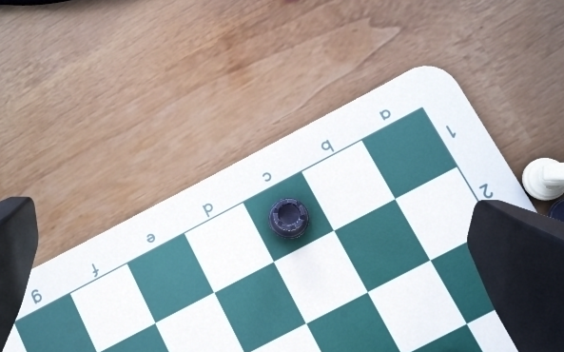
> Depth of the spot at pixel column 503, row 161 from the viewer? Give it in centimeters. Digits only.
33.0
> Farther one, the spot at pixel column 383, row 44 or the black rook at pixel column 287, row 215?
spot at pixel column 383, row 44
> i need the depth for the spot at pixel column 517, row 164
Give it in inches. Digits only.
13.1
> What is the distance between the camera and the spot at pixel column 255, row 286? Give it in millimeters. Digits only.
320
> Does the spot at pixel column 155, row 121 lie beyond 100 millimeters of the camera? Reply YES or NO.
YES
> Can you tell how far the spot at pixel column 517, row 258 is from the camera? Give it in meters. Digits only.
0.102
